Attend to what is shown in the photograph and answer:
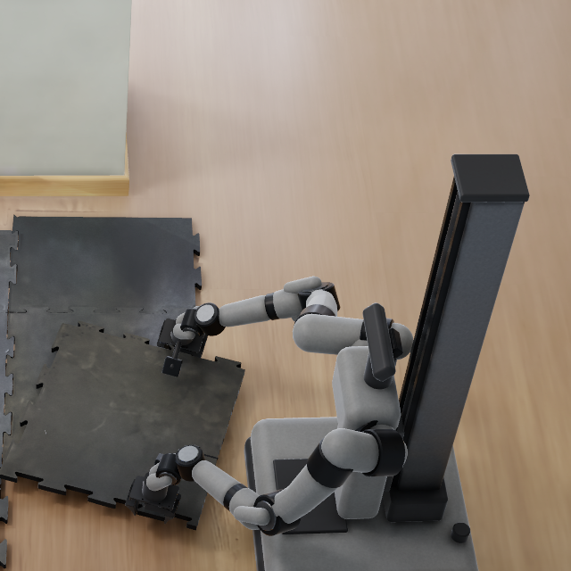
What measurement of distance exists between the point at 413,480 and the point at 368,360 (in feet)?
1.32

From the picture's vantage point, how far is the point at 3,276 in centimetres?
440.8

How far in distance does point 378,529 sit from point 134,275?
3.484 feet

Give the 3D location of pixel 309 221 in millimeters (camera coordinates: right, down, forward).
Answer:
(65, -175, 4670)

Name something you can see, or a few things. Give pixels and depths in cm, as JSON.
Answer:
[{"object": "dark grey floor tile", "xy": [71, 260], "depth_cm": 446.8}]

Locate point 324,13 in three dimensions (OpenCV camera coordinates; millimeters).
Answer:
(120, -841, 5263)

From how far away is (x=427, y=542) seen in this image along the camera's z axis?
3784 millimetres

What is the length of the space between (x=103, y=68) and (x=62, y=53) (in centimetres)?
11.5

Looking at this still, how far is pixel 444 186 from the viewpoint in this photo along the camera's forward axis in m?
4.82

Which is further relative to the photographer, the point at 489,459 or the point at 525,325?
the point at 525,325

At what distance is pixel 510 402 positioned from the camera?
432.2 centimetres

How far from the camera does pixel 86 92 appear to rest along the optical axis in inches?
172.45

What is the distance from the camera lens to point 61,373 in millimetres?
4163

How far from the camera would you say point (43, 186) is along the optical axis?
460.2 centimetres

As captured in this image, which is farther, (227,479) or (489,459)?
(489,459)

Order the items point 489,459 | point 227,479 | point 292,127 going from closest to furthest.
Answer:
point 227,479 → point 489,459 → point 292,127

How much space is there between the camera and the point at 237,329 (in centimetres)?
439.1

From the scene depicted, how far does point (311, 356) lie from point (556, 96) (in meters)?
1.30
